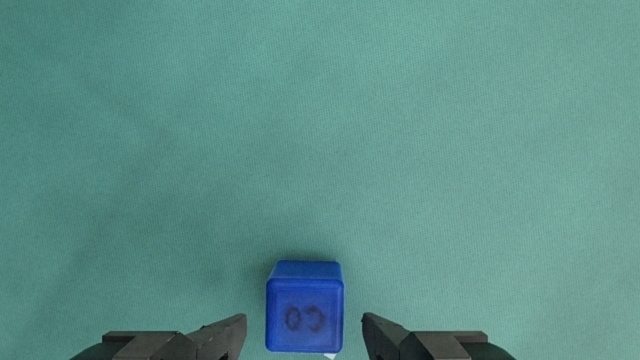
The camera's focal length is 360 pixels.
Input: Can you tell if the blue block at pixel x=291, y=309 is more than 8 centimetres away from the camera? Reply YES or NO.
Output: YES
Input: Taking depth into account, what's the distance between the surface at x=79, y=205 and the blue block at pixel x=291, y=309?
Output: around 14.8 centimetres
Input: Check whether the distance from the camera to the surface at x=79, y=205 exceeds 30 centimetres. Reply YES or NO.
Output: NO
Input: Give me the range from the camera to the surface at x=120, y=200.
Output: around 22.3 centimetres
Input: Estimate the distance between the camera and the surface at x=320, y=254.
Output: around 22.4 centimetres
